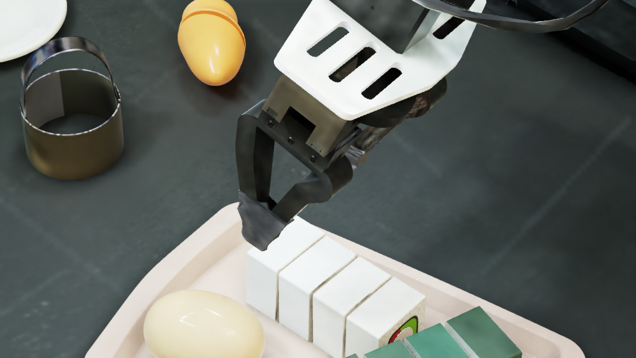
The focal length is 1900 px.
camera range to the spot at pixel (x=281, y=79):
80.1 centimetres.
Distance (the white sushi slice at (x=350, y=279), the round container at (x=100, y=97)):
21.7 centimetres.
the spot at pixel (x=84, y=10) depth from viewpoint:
116.3 centimetres.
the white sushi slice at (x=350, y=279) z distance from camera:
94.4 centimetres.
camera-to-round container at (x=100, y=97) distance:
107.9 centimetres.
